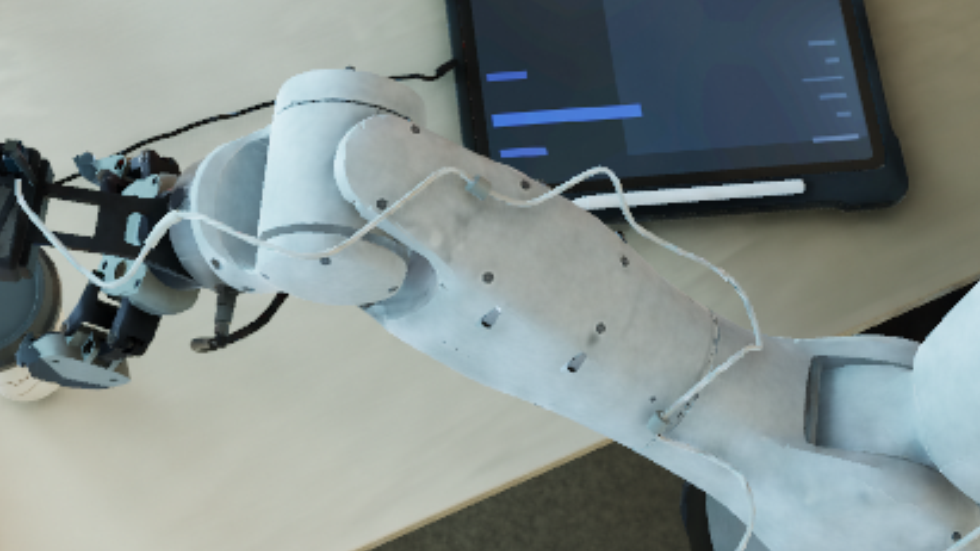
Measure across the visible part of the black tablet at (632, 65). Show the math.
Real span: about 30.6 cm
Endpoints: (453, 80), (874, 46)
Span in the image = sqrt((874 - 453)^2 + (80 - 46)^2) = 422 px
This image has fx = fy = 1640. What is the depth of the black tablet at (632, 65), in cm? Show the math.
Depth = focal length * real span / span in the image = 1640 * 30.6 / 422 = 118.9 cm
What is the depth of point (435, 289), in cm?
79.2
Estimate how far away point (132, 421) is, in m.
1.13
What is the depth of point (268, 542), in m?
1.10
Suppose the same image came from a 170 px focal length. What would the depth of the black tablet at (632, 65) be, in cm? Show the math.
Depth = focal length * real span / span in the image = 170 * 30.6 / 422 = 12.3 cm
